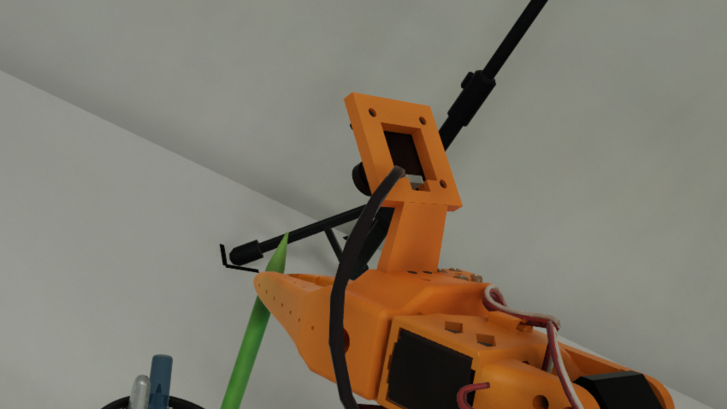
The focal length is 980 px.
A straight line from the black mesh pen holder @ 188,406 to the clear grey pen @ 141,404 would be 3.1 centimeters long.
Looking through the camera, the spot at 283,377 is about 69.2 centimeters away.
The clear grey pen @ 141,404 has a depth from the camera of 45.2 centimeters.
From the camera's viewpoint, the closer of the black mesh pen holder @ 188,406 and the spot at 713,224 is the black mesh pen holder @ 188,406.
